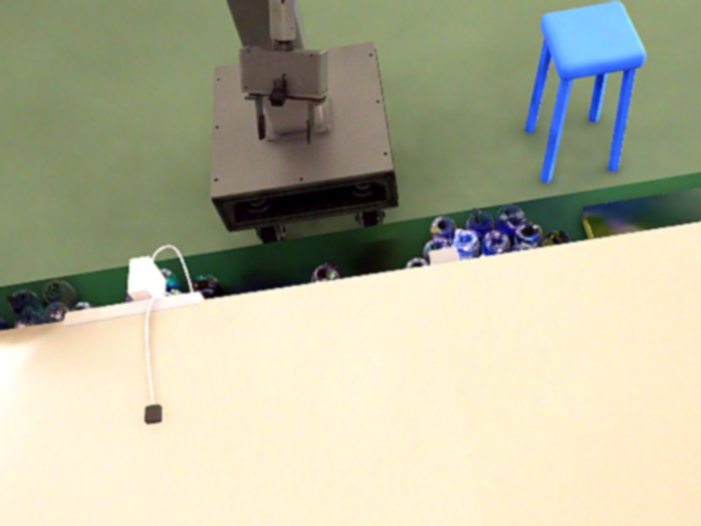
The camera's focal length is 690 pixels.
Q1. Please verify whether the lens is less than 2m from the white box located at column 145, row 288.
[A] Yes
[B] No
A1. A

Q2. Please verify whether the lens is less than 2m from the surface at column 130, row 138.
[A] No
[B] Yes
A2. A

Q3. Please verify whether the lens is less than 1m from the surface at column 521, row 191.
[A] Yes
[B] No
A3. B

